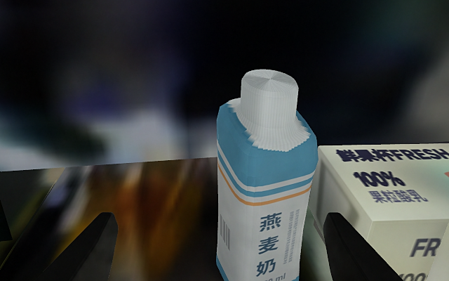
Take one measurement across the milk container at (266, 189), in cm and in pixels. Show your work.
Actual span ≈ 5.7 cm
Edge pixels: (218, 189), (310, 189)
Span in pixels = 310 - 218 = 92 px
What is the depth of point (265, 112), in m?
0.15
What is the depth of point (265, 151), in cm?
15.2
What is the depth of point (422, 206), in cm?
14.0
